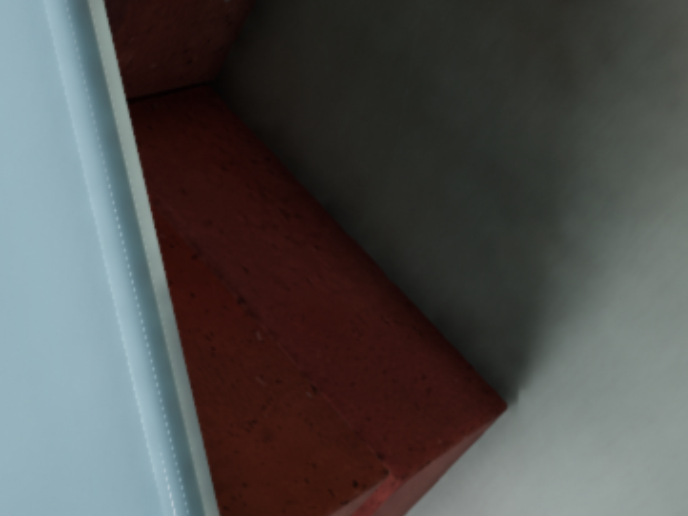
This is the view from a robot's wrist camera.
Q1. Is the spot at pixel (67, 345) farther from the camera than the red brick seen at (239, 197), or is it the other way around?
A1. red brick seen at (239, 197)

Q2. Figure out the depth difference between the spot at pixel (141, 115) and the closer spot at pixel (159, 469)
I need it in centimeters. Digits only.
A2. 21.4

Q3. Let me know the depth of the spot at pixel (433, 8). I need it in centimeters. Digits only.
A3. 30.6

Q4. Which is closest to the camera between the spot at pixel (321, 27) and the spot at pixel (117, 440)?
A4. spot at pixel (117, 440)

